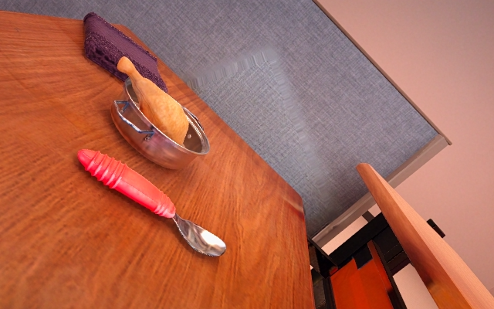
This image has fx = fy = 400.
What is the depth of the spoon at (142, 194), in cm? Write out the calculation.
Physical size ≈ 13.1 cm
Opposite edges: (80, 149), (224, 253)
Size in pixels = √((224 - 80)² + (253 - 149)²) = 178 px
Distance from the camera = focal length · physical size / size in pixels = 400 · 13.1 / 178 = 29.4 cm
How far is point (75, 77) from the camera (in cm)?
36.1
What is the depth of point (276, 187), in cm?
59.3
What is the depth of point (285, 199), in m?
0.582
